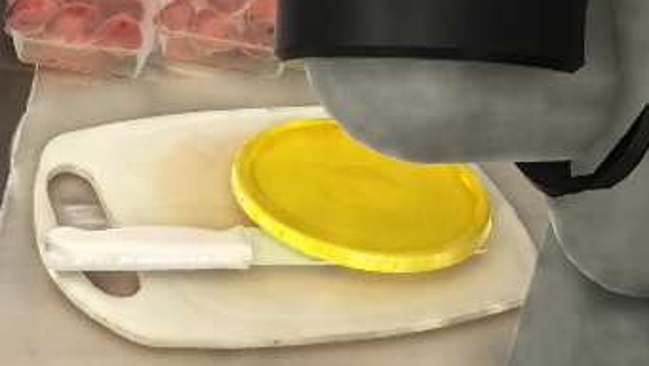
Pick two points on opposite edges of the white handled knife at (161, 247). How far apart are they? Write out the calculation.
Actual span ~ 15.4 cm
Edges: (42, 249), (292, 246)
Apparent span = sqrt((292 - 42)**2 + (249 - 246)**2) = 250 px
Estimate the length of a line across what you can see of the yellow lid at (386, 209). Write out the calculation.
Actual span ~ 16.3 cm
Edges: (236, 157), (483, 243)
Apparent span = sqrt((483 - 236)**2 + (243 - 157)**2) = 262 px
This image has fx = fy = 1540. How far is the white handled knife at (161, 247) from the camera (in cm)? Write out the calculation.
Depth = focal length * actual span / apparent span = 1540 * 15.4 / 250 = 94.9 cm
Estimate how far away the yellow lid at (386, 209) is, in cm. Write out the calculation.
Depth = focal length * actual span / apparent span = 1540 * 16.3 / 262 = 95.8 cm
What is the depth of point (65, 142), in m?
1.009
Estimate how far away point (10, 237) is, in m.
0.928
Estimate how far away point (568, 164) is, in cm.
48.6
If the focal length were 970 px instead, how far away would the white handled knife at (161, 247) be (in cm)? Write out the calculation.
Depth = focal length * actual span / apparent span = 970 * 15.4 / 250 = 59.8 cm
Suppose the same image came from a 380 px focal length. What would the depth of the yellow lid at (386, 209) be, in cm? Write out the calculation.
Depth = focal length * actual span / apparent span = 380 * 16.3 / 262 = 23.6 cm
